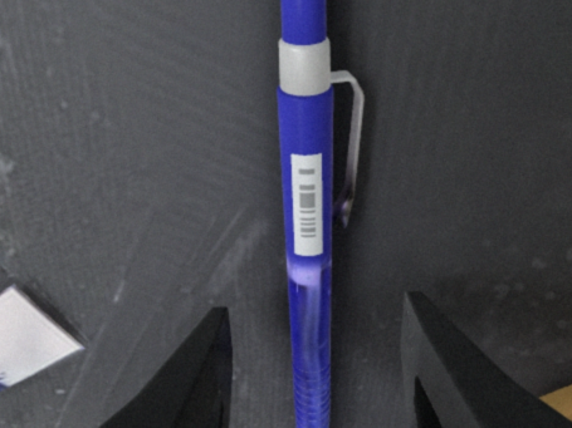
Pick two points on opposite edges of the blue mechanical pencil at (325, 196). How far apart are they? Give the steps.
Actual size: about 1.3 cm
Endpoints: (282, 199), (354, 195)
Size in the image = sqrt((354 - 282)^2 + (199 - 195)^2) = 72 px
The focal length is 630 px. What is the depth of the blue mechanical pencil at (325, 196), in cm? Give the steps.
Depth = focal length * actual size / size in the image = 630 * 1.3 / 72 = 11.4 cm
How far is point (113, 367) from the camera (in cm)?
13.6
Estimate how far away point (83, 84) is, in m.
0.102
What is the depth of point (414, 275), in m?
0.123
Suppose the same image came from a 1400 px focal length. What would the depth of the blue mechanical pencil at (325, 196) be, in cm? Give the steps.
Depth = focal length * actual size / size in the image = 1400 * 1.3 / 72 = 25.3 cm
